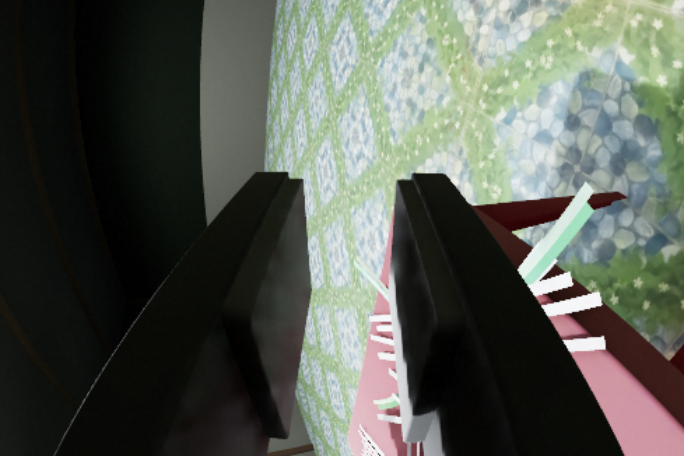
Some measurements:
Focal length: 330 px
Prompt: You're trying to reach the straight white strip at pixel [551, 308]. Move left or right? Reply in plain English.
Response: For the straight white strip at pixel [551, 308], it's right.

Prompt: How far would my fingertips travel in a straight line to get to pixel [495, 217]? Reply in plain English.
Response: 0.321 metres away.

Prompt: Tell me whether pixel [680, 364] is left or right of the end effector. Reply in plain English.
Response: For pixel [680, 364], it's right.

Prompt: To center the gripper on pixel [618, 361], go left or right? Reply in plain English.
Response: Pixel [618, 361]? right.

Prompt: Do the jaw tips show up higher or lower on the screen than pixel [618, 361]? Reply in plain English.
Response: The jaw tips are higher in the photo.

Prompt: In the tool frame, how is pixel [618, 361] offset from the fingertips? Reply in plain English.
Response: In the end effector's own frame, reaching pixel [618, 361] takes a move of 0.164 metres right, 0.110 metres down and 0.036 metres forward.

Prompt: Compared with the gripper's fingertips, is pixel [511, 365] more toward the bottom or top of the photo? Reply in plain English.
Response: Pixel [511, 365] is closer to the bottom edge than the gripper's fingertips.

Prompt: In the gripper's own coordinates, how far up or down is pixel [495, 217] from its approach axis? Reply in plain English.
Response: The TCP, moving up or down in the gripper's own frame to center on pixel [495, 217], needs to go 0.123 metres down.

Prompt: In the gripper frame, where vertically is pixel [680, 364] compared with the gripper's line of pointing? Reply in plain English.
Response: You need 0.127 metres down.

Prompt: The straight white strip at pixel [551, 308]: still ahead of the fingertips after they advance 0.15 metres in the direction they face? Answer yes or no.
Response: no

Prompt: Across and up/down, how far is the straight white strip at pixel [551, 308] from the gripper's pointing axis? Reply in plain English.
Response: The sideways and vertical offset from the gripper's axis to the straight white strip at pixel [551, 308] is 0.134 metres right and 0.107 metres down.

